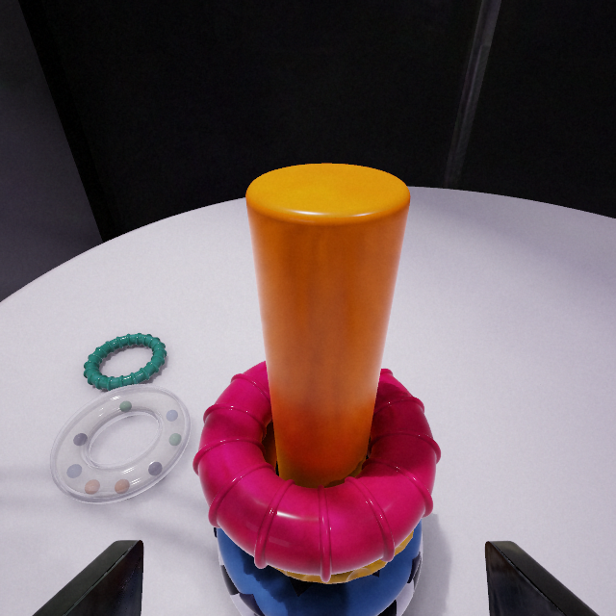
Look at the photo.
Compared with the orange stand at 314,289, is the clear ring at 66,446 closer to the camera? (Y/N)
N.
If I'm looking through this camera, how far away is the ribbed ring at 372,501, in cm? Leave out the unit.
12
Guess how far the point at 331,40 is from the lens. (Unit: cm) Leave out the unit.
102
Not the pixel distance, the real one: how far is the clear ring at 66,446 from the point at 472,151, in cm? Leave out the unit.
114
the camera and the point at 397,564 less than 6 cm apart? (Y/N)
N.
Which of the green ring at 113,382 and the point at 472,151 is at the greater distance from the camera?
point at 472,151
